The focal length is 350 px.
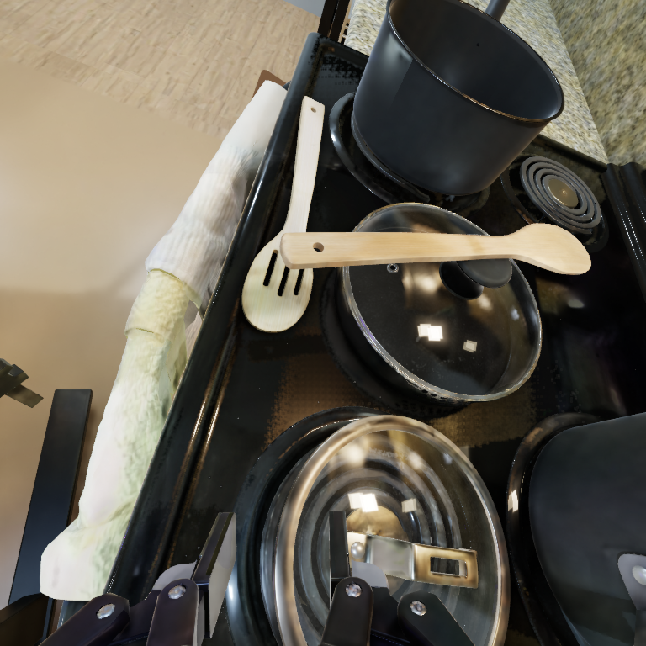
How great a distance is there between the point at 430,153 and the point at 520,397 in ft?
0.850

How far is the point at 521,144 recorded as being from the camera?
36.0 cm

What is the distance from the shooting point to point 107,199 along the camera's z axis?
1.316 m

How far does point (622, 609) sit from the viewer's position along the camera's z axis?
0.670ft

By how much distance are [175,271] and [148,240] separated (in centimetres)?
109.6

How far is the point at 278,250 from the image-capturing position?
1.019ft

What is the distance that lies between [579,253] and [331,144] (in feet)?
0.939

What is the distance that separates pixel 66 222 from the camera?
1.230 m

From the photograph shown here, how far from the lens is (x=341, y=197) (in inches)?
15.12

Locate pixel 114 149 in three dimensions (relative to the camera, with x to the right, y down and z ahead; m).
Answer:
(-0.841, -0.702, 1.424)

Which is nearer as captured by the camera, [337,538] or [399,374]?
[337,538]

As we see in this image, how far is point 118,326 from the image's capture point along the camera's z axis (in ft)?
3.713

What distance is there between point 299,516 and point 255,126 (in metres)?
0.468

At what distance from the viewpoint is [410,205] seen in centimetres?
35.7

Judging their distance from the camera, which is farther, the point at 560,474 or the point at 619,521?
the point at 560,474

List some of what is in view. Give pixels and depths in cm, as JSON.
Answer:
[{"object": "black pan", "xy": [454, 92], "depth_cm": 31.0}, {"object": "wooden spoon", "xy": [563, 249], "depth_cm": 31.2}]

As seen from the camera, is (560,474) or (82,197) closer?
(560,474)

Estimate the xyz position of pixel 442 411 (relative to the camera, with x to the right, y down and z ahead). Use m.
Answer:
(0.104, 0.077, 0.307)
